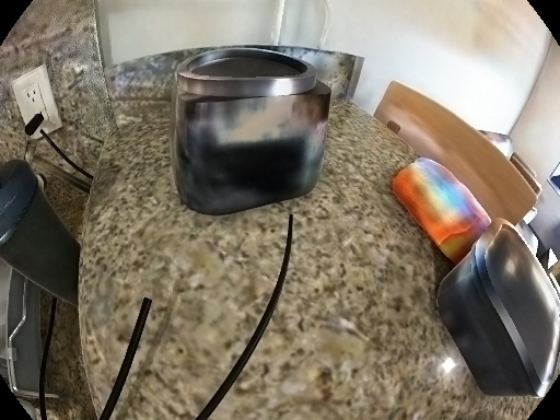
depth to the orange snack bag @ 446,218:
0.18 metres
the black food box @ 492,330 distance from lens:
0.09 metres
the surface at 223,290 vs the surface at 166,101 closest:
the surface at 223,290
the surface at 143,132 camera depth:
0.28 metres
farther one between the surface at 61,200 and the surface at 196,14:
the surface at 61,200
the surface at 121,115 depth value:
0.27 metres
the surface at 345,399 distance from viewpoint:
0.11 metres
